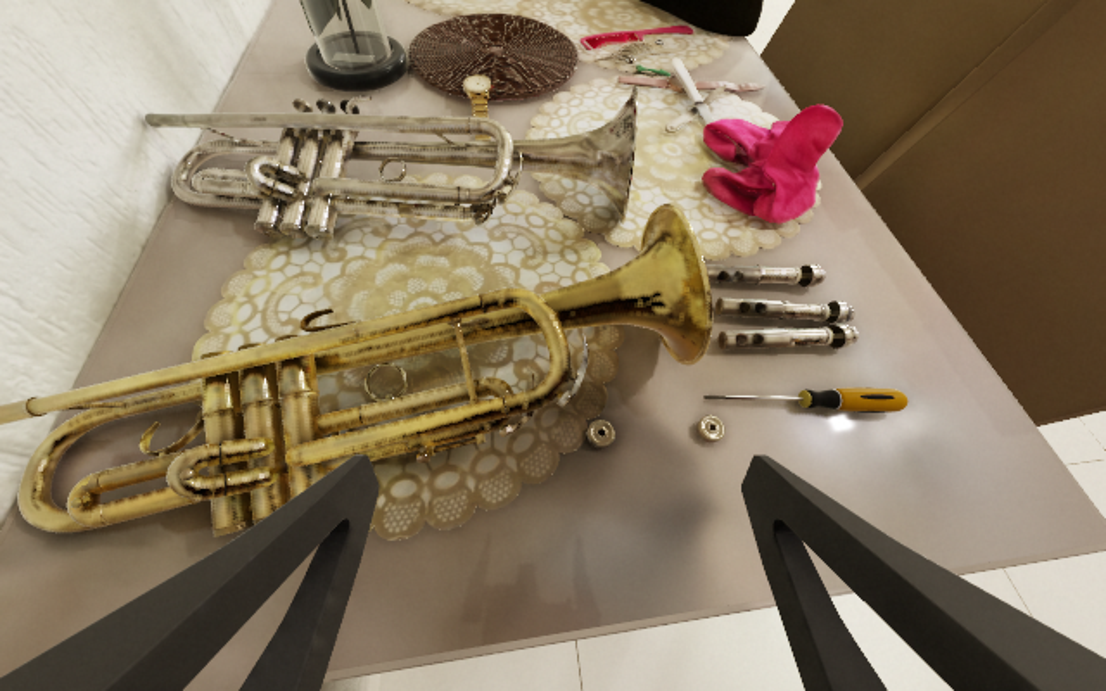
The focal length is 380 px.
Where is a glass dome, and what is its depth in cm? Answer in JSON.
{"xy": [367, 80], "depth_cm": 49.5}
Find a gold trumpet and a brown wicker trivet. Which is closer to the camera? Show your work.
Gold trumpet: pixel (263, 450), depth ≈ 23.4 cm
Brown wicker trivet: pixel (488, 45), depth ≈ 57.2 cm
Comparison: 23.4 < 57.2
Answer: gold trumpet
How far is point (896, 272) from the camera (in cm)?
40.5
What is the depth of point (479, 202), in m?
0.335
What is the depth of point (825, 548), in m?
0.073
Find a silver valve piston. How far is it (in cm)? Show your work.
Location: (785, 310)
Opposite edges: (715, 309), (855, 313)
Size in the image = √((855 - 715)² + (313 - 309)²) = 140 px
Actual size ≈ 12.5 cm
Distance from the camera = focal length × actual size / size in the image = 380 × 12.5 / 140 = 33.9 cm
